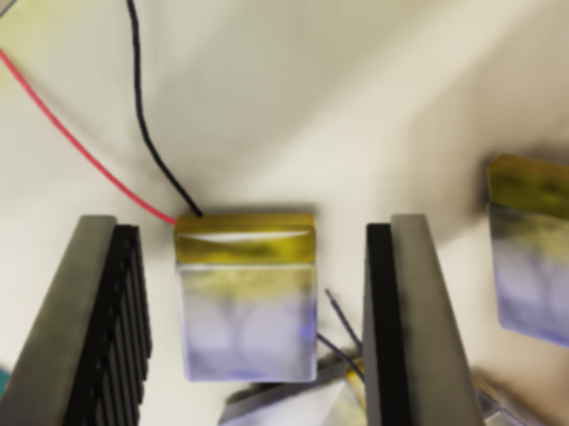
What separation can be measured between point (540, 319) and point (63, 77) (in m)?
0.073

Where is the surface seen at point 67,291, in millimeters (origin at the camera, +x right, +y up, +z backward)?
(-24, -9, -119)

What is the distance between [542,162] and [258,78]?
3.8 cm

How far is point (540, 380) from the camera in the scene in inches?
6.52

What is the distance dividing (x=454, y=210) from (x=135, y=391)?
0.051 metres

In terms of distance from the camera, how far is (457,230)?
148 mm

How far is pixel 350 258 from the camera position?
0.152 m

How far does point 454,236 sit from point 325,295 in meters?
0.021

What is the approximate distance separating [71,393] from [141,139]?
43 millimetres

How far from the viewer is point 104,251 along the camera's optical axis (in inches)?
4.96

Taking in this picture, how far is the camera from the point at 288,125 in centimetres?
13.9

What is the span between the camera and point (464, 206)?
0.479ft

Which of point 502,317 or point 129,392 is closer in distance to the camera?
point 129,392

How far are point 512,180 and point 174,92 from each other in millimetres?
45

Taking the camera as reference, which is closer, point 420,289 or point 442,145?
point 420,289

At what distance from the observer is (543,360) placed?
6.43 inches

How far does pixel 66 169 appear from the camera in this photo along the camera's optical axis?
5.63 inches

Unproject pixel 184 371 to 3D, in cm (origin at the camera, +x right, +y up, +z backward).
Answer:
(-1.5, -2.4, -15.8)

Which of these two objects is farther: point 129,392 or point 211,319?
point 211,319

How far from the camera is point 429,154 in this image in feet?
0.462

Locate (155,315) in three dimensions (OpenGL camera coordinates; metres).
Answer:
(-0.019, -0.015, -0.158)
